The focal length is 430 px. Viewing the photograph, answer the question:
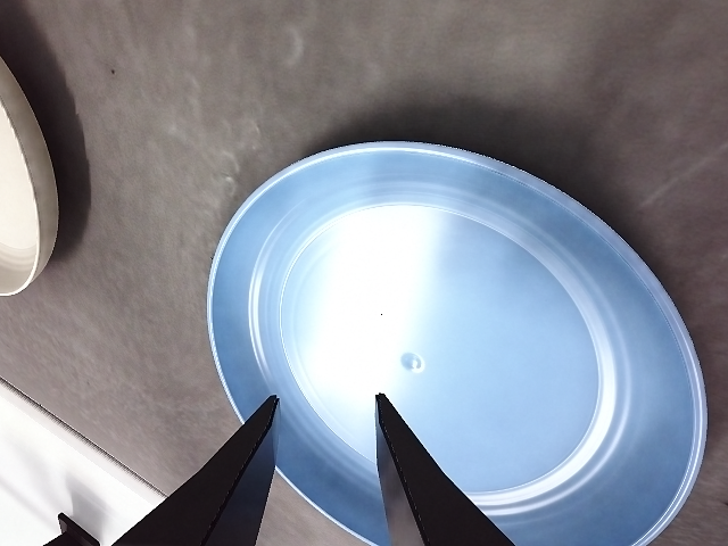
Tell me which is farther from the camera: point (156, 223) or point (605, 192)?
point (156, 223)

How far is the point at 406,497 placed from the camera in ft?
0.301

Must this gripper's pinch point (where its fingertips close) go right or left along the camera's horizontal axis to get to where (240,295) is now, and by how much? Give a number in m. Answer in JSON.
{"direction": "left", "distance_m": 0.050}

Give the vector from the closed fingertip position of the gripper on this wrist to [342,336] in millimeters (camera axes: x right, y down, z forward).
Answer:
(1, -13, 70)

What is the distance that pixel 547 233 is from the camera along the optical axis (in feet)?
0.478

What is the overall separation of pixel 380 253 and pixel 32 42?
0.753 feet

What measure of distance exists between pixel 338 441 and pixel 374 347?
0.227 ft

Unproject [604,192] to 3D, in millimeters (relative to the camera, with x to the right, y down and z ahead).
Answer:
(78, -26, 143)

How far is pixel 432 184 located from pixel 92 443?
41.8 cm

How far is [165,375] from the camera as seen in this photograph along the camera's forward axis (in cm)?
29.3

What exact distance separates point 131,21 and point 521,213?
19.5 cm

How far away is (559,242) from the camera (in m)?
0.145

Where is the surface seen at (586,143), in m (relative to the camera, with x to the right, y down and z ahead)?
(0.071, -0.041, 0.140)

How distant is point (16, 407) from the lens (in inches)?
16.96

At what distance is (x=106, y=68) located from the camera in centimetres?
21.2

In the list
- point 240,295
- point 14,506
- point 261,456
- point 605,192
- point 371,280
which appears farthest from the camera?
point 14,506

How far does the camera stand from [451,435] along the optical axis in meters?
0.199

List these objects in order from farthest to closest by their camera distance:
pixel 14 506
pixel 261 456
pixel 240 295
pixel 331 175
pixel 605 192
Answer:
pixel 14 506 → pixel 240 295 → pixel 331 175 → pixel 605 192 → pixel 261 456

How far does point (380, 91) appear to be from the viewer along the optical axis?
160 millimetres

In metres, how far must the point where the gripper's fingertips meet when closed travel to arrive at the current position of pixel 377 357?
0.068

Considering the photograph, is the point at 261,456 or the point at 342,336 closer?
the point at 261,456

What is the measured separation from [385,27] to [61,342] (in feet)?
1.150

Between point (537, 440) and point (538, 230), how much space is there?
0.301 ft

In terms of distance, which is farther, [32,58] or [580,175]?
[32,58]

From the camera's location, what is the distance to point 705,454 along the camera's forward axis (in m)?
0.160

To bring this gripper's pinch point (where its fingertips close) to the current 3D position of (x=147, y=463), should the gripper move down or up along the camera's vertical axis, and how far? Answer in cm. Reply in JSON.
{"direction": "down", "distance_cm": 11.9}

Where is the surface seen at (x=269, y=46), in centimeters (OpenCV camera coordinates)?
(-3.9, -9.2, 17.1)
